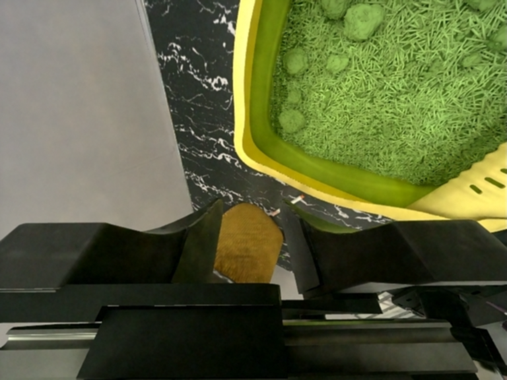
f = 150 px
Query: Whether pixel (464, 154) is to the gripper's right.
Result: yes
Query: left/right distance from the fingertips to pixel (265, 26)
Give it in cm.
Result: 1.7 cm right
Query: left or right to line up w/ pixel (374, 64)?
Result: right
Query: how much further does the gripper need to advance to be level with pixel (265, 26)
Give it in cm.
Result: about 19.8 cm
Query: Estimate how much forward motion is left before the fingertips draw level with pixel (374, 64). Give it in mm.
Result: about 156 mm
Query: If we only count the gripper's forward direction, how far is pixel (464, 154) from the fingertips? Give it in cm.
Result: about 8.1 cm
